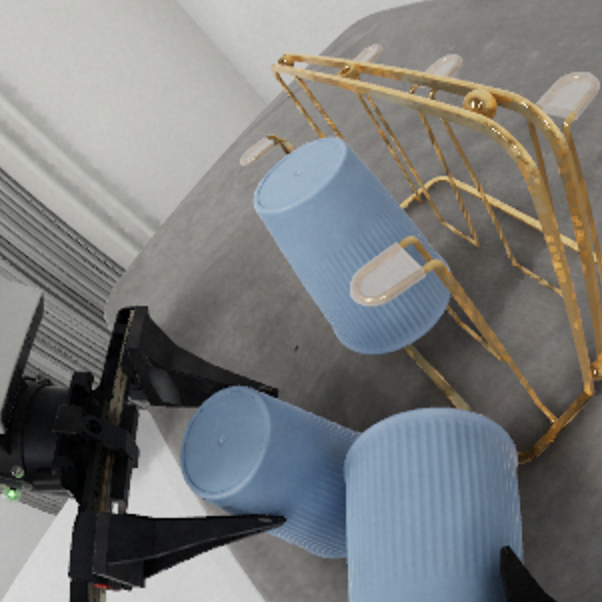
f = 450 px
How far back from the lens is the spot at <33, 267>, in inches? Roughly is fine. Roughly 48 inches
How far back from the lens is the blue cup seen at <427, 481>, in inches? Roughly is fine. Roughly 6 inches
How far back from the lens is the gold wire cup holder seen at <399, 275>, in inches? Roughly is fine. Roughly 6 inches
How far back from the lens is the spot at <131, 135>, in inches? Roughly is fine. Roughly 50 inches
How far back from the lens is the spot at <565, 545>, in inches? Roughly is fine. Roughly 7 inches
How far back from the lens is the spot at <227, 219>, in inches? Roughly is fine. Roughly 23 inches
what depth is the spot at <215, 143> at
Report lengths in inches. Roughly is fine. Roughly 56 inches
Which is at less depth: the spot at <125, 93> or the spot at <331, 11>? The spot at <331, 11>
